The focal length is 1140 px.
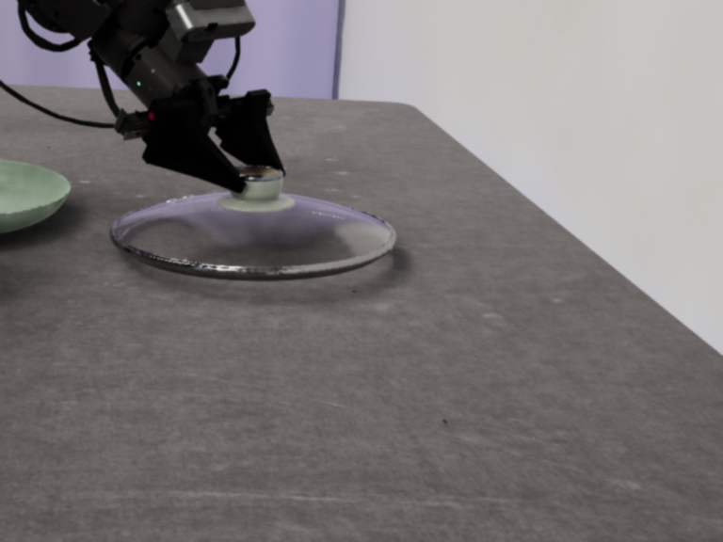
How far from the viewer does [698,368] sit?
792mm

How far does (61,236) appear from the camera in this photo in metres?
0.96

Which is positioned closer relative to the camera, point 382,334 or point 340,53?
point 382,334

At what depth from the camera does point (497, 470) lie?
0.63 m

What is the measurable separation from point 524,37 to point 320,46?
115.0cm

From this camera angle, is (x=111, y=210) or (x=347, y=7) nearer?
(x=111, y=210)

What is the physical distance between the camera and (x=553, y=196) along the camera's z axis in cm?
118.7

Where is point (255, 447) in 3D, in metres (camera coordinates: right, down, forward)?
(-0.059, 0.098, 0.633)

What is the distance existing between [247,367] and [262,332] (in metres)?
0.06

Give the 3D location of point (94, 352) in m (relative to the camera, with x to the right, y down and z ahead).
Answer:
(-0.172, 0.053, 0.737)

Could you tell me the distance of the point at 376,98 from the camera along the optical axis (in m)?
2.06

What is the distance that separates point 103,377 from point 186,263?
0.547 feet

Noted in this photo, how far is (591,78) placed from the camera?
1092 millimetres

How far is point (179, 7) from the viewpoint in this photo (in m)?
0.92

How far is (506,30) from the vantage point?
1.34 m

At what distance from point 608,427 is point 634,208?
350 mm

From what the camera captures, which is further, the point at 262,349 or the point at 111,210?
the point at 111,210
